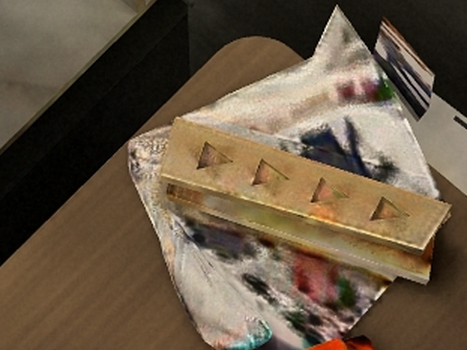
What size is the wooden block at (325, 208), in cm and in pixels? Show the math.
Actual size ~ 20.4 cm
Endpoints: (163, 156), (433, 243)
Size in the image = sqrt((433 - 163)**2 + (243 - 156)**2) = 284 px
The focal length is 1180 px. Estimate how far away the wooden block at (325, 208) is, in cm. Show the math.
Distance from the camera = focal length * actual size / size in the image = 1180 * 20.4 / 284 = 84.8 cm
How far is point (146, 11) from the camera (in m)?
1.24
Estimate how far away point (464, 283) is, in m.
0.88
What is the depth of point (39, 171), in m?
1.23
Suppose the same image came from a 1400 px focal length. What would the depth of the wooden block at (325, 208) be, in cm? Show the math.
Distance from the camera = focal length * actual size / size in the image = 1400 * 20.4 / 284 = 100.6 cm
